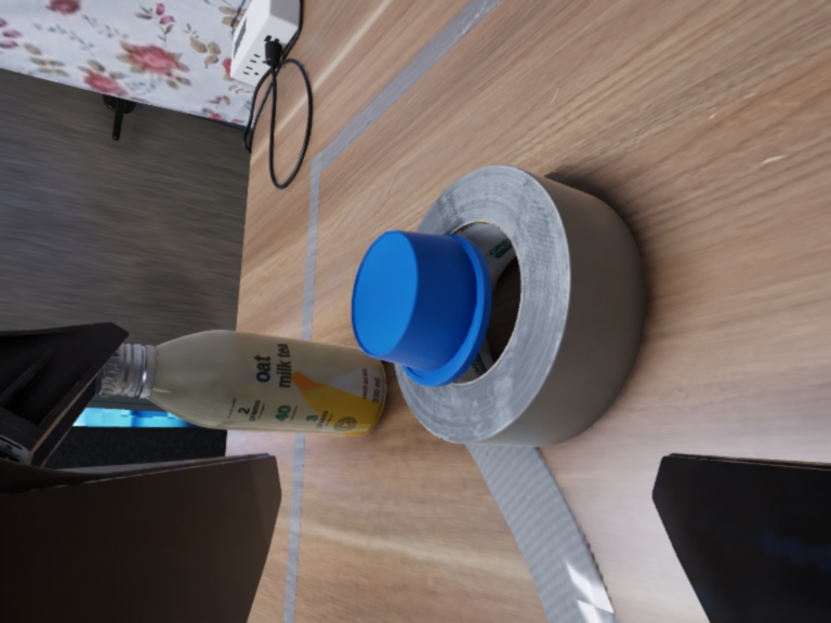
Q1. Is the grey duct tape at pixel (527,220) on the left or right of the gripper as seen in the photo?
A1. right

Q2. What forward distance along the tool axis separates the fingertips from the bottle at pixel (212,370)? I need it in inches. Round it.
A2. about 8 in

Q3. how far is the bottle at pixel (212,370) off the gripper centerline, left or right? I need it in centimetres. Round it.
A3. 13 cm to the left

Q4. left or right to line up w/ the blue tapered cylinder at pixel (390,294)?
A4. left

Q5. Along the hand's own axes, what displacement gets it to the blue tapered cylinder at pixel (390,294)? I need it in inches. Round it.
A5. 1 in to the left, then 2 in down, then 6 in forward

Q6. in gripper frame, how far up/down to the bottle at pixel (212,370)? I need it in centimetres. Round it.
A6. 13 cm down

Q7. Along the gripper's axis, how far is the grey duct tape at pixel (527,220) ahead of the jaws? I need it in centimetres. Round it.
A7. about 16 cm

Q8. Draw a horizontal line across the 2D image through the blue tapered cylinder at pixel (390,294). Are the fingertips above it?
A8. no

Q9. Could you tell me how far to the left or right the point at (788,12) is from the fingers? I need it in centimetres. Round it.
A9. 13 cm to the right

